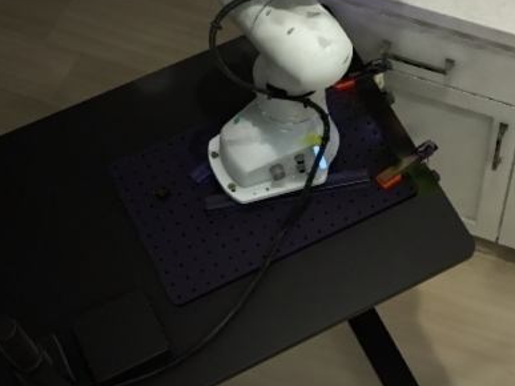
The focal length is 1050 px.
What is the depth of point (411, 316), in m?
2.622
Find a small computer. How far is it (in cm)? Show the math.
Location: (125, 345)
Edges: (85, 355), (156, 322)
Span in pixels = √((156 - 85)² + (355 - 322)²) = 78 px
Actual span ≈ 11.9 cm
Distance = focal length × actual span / span in pixels = 1050 × 11.9 / 78 = 160.2 cm
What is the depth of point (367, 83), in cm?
194.0
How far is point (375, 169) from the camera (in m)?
1.835
